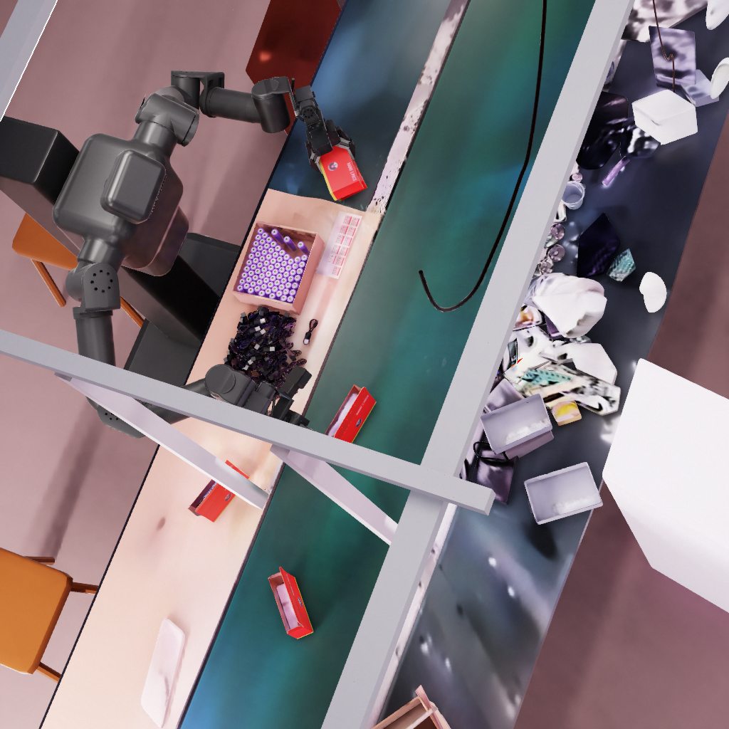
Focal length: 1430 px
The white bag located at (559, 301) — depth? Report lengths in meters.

3.49 meters from the camera.

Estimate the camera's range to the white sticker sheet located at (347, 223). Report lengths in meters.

It's roughly 3.83 meters from the lens.

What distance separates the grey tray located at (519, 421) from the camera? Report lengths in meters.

I'd estimate 3.47 meters.

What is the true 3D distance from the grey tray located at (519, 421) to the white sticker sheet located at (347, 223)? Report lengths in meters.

Estimated: 0.76 meters.

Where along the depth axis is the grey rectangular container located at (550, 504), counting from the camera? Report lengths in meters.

The depth is 3.41 meters.

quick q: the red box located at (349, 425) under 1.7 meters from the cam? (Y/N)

N

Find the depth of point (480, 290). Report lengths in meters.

Roughly 3.67 meters.

